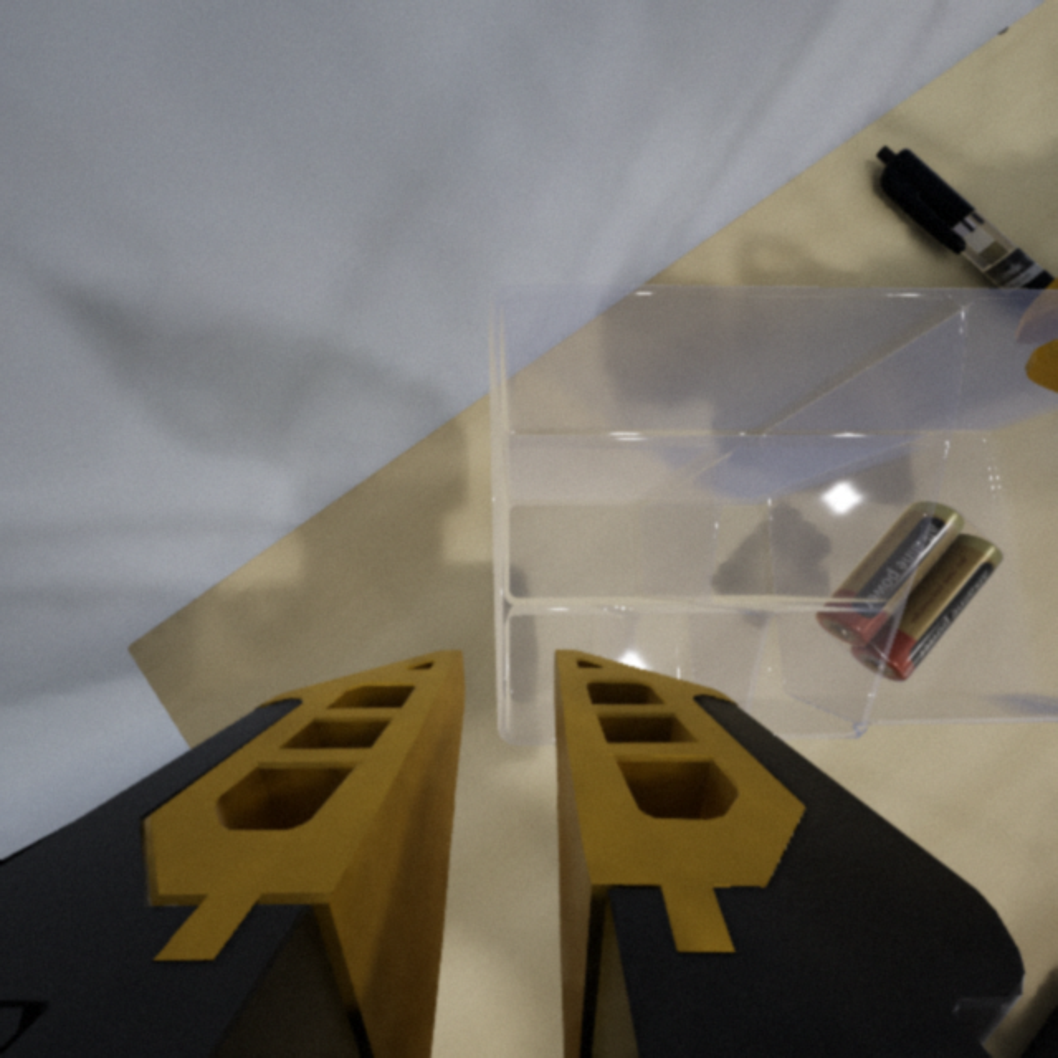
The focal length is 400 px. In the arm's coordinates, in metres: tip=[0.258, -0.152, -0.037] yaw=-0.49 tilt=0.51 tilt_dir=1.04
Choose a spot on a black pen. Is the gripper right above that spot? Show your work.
Black pen: at (951, 232)
Where the gripper would land: (511, 644)
Gap right in the image ≈ 0.200 m
Gap up in the image ≈ 0.179 m
Image right, in the arm's axes = (cos(yaw), sin(yaw)) = (cos(-0.49), sin(-0.49)) = (0.882, -0.471)
Image up, in the arm's axes = (-sin(yaw), cos(yaw)) = (0.471, 0.882)
Move = gap right * image right + gap up * image up = 0.200 * (0.882, -0.471) + 0.179 * (0.471, 0.882) = (0.261, 0.064) m
Target = tip + move = (0.258, -0.152) + (0.261, 0.064) = (0.519, -0.088) m
Distance to move = sqrt(0.261^2 + 0.064^2) = 0.269 m
Lined up (within 0.02 m)? 0.269 >= 0.02, so no
